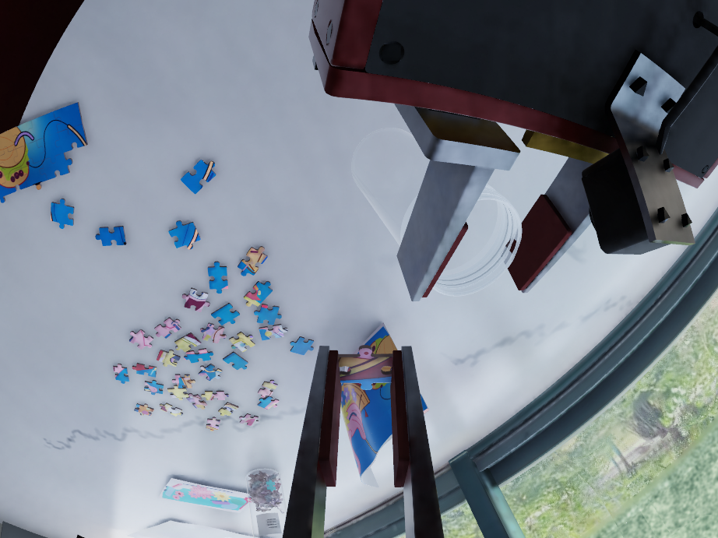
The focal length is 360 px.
Prompt: Now determine: the clear jar seen at (257, 483) or point (307, 508), which is farther from the camera?
Response: clear jar seen at (257, 483)

Prompt: How far is point (251, 54) from me, looking through this camera? I need it in cm. Digits only.
Response: 18.5

Prompt: From where this photo was taken, how far away is point (699, 198)? I need it in cm. Digits only.
Response: 38.7

